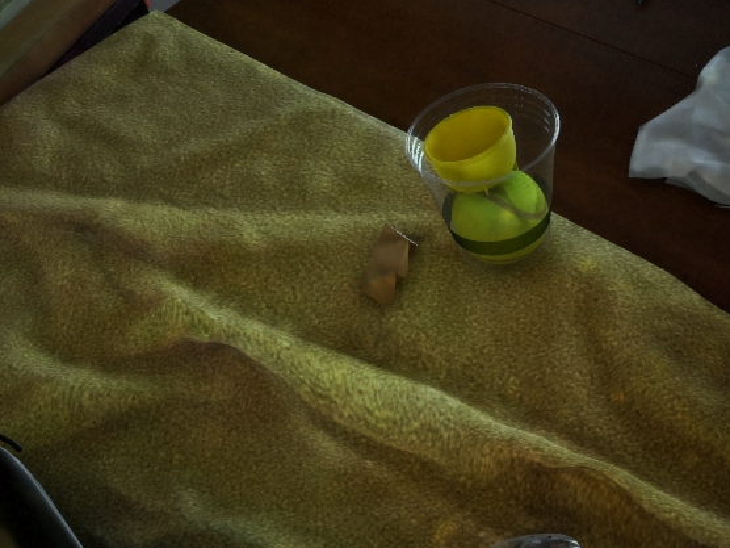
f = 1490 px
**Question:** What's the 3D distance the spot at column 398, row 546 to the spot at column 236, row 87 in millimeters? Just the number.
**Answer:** 496

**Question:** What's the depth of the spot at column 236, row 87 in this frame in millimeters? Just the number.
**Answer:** 1218

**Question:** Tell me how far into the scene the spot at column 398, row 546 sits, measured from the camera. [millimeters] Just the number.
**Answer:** 848

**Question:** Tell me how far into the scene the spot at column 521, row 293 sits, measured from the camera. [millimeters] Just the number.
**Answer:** 970

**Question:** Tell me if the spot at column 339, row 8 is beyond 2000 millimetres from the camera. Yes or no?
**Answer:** No.

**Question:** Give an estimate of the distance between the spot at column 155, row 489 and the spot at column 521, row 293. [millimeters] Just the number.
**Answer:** 265

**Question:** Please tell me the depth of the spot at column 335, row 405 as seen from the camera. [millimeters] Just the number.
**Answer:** 943

